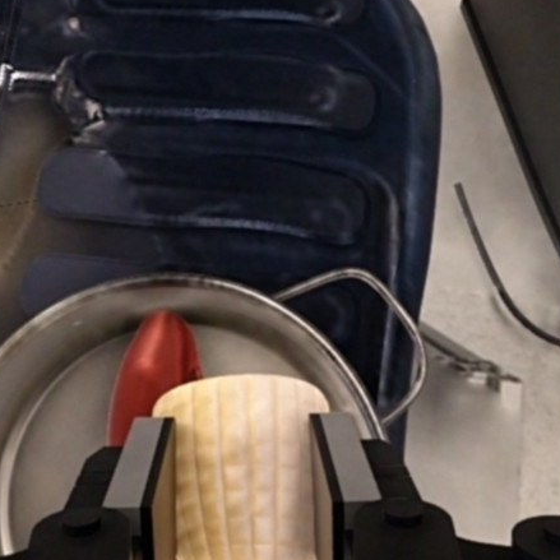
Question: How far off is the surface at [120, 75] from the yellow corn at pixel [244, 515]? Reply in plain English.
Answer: The distance is about 0.137 metres.

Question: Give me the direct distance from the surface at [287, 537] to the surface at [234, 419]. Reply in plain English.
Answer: It's about 0.021 metres.

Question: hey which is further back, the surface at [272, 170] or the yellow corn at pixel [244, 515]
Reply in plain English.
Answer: The surface at [272, 170] is the farther one.

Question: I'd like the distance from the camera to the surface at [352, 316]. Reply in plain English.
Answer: Maybe 0.222 metres.

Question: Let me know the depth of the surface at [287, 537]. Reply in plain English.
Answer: 0.145 metres from the camera.

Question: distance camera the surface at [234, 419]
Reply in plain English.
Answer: I'd estimate 0.149 metres.

